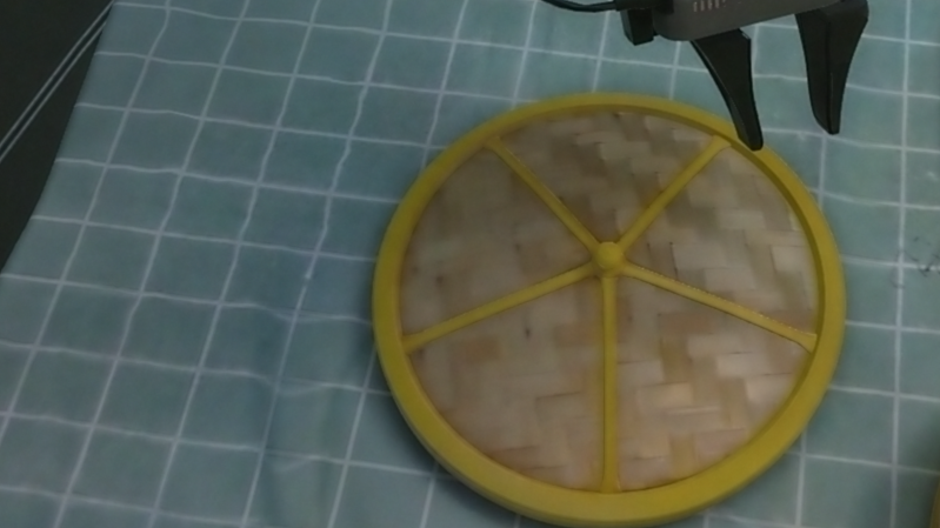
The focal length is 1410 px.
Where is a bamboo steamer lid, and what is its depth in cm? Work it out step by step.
Position in the image: (598, 398)
Edge pixels: (371, 311), (845, 311)
Size in pixels = 845 - 371 = 474 px
Real size ~ 25.7 cm
Distance from the camera = focal length * real size / size in pixels = 1410 * 25.7 / 474 = 76.4 cm
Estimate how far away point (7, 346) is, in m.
0.782
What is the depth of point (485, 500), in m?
0.726
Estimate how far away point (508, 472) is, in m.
0.717
